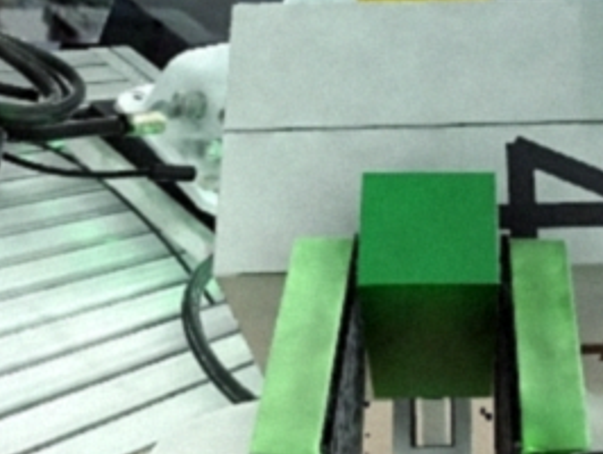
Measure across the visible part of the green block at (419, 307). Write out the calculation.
Real size ≈ 1.6 cm
Edges: (361, 307), (498, 307)
Apparent size = 498 - 361 = 137 px
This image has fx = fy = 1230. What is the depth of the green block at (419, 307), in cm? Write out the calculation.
Depth = focal length × real size / apparent size = 1230 × 1.6 / 137 = 14.4 cm
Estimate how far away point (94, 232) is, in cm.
90.6
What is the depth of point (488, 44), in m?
0.187
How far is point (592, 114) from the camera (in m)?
0.181
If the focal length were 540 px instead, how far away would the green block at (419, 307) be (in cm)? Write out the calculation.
Depth = focal length × real size / apparent size = 540 × 1.6 / 137 = 6.3 cm
